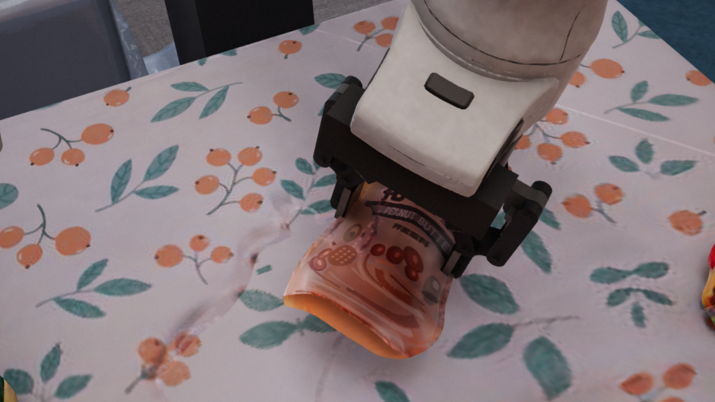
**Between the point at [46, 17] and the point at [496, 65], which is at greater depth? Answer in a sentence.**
The point at [46, 17] is the farther one.

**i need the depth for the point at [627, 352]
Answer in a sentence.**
The depth is 22.3 inches.

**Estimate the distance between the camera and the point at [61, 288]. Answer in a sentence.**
It's roughly 24.6 inches from the lens.

